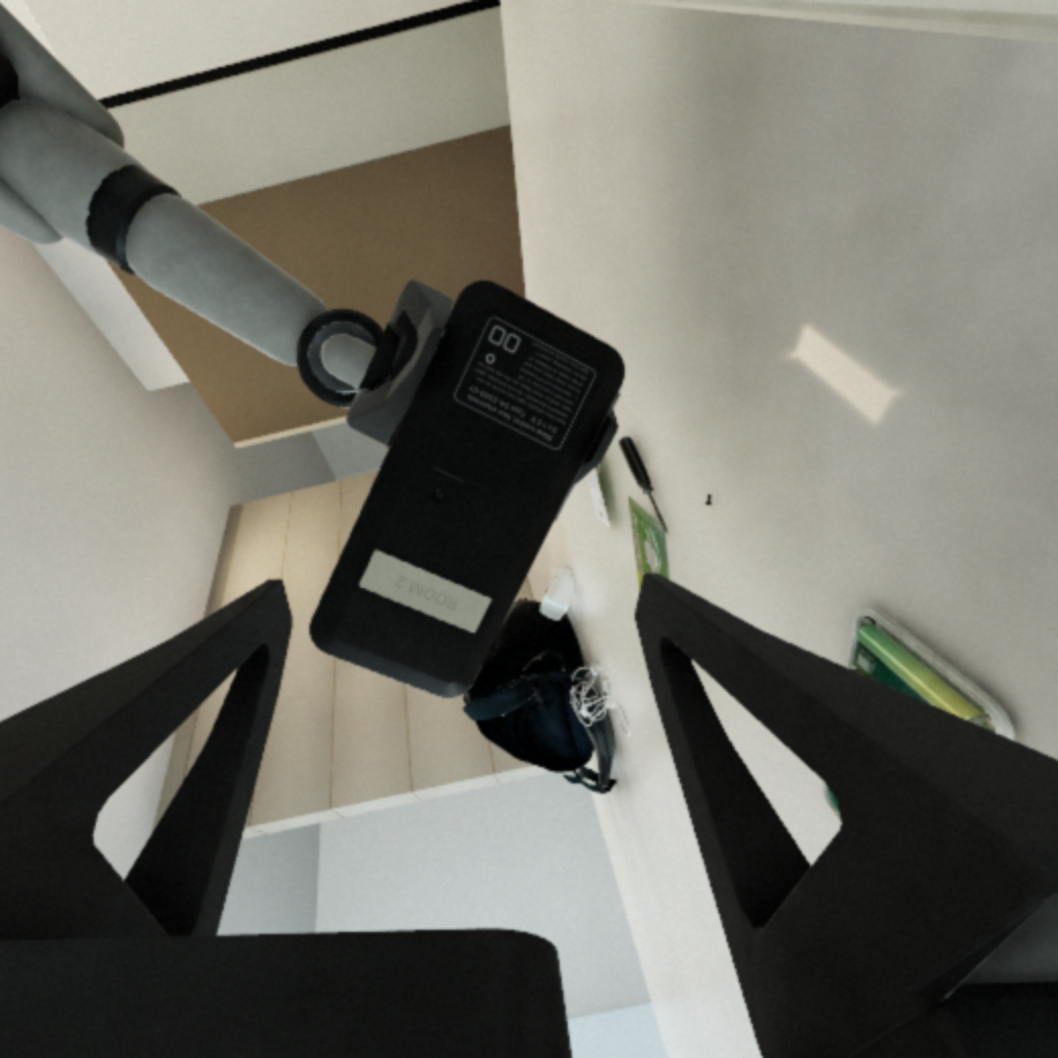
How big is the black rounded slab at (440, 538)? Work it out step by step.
Real size ≈ 12.6 cm
Edges: (374, 672), (553, 314)
Size in the image = √((553 − 374)² + (672 − 314)²) = 400 px
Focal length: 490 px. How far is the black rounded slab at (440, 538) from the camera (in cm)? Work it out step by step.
Distance from the camera = focal length × real size ÷ size in the image = 490 × 12.6 ÷ 400 = 15.4 cm
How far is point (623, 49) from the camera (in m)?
0.28
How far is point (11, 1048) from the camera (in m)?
0.03
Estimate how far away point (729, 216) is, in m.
0.22
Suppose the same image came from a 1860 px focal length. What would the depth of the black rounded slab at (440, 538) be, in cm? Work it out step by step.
Distance from the camera = focal length × real size ÷ size in the image = 1860 × 12.6 ÷ 400 = 58.6 cm
